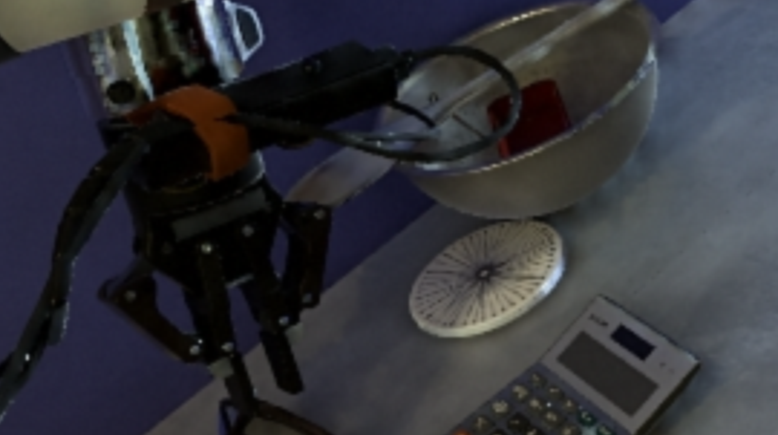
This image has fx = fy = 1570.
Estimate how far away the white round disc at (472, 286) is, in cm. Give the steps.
Physical size ≈ 10.3 cm
Opposite edges: (412, 316), (561, 242)
Apparent size = √((561 - 412)² + (316 - 242)²) = 166 px
Distance = focal length · physical size / apparent size = 1570 · 10.3 / 166 = 97.4 cm
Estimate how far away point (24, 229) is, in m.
0.930
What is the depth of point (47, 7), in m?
0.667
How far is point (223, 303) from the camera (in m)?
0.840
